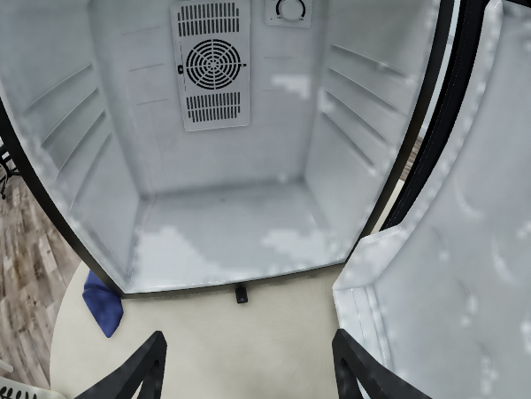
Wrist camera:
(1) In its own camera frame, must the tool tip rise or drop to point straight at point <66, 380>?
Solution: down
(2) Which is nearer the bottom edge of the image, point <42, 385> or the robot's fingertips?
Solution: point <42, 385>
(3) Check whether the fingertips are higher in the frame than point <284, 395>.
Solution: yes
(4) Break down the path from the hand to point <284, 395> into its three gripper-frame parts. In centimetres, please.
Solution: 5.2 to the right; 24.6 down; 5.9 forward
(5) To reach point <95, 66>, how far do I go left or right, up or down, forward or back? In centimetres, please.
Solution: 22.2 to the left; 18.4 up; 25.4 forward
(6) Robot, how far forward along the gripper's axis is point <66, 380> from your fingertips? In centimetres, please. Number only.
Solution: 3.3
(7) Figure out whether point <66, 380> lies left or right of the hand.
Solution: left
